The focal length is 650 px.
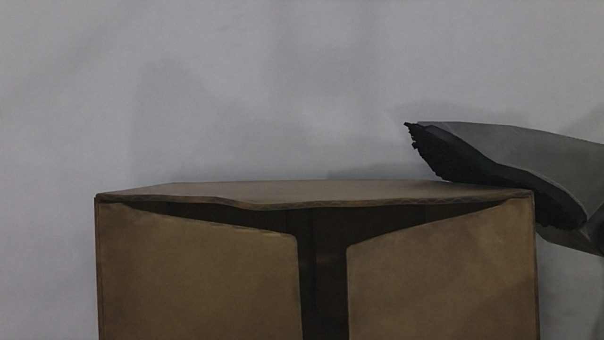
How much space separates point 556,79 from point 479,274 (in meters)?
0.11

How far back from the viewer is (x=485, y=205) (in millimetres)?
147

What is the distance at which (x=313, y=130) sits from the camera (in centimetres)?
20.4

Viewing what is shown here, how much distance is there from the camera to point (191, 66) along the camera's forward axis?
7.94 inches

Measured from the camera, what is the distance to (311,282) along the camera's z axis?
0.20 meters

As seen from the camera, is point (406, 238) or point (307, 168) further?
point (307, 168)

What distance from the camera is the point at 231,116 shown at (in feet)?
0.66

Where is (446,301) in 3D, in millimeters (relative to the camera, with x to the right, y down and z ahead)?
(27, 25, 122)

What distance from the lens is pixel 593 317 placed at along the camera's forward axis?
0.682 ft

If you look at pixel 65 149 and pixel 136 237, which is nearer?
pixel 136 237

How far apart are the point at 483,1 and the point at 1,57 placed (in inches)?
5.96

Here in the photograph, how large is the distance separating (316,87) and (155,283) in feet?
0.34

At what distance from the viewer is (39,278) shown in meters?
0.20

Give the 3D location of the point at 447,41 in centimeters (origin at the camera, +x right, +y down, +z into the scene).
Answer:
(4.6, -4.1, 20.6)

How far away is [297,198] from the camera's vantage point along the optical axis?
0.13 m

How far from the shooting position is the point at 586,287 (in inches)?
8.18

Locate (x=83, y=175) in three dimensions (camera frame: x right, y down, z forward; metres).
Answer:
(-0.067, 0.002, 0.199)

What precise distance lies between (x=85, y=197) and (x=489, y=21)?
0.14 metres

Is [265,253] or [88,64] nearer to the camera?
[265,253]

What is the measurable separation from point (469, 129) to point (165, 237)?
2.56 inches

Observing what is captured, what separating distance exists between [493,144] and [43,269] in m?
0.14
